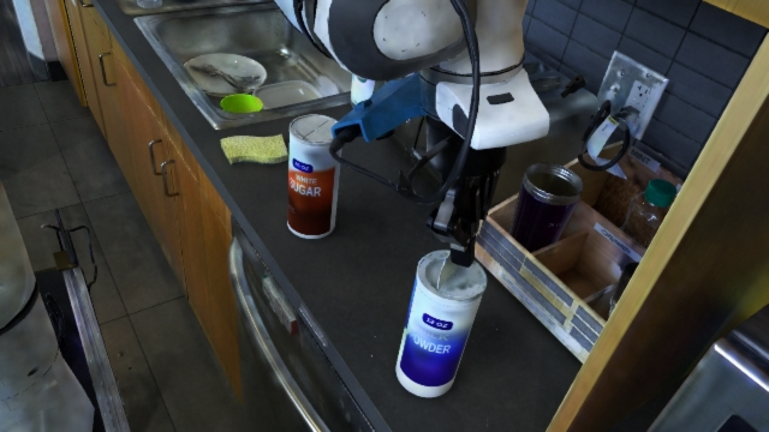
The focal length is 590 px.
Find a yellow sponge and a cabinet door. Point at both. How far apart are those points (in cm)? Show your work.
Yellow sponge: pixel (272, 148), depth ≈ 107.6 cm
Cabinet door: pixel (145, 145), depth ≈ 162.4 cm
Difference in the image plane ≈ 45.6 cm
Depth difference = 162.4 − 107.6 = 54.8 cm
Total distance = √(difference in the image plane² + depth difference²) = √(45.6² + 54.8²) = 71.3 cm
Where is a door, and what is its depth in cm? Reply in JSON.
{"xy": [115, 131], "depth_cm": 202.6}
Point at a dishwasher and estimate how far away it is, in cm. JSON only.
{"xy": [279, 367], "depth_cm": 83.1}
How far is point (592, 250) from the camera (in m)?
0.895
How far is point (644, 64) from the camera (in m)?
0.956
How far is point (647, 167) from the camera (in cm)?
96.4
